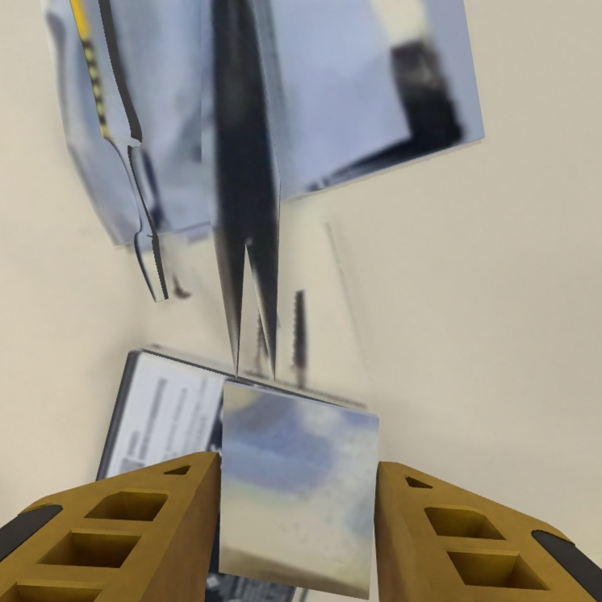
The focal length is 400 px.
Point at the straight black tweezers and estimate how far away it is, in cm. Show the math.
Position in the image: (244, 154)
Edges: (206, 195), (280, 184)
Size in pixels = √((280 − 206)² + (195 − 184)²) = 75 px
Actual size ≈ 2.0 cm
Depth = focal length × actual size / size in pixels = 400 × 2.0 / 75 = 10.7 cm
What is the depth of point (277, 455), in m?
0.092
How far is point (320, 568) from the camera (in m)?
0.092
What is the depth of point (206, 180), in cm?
10.5
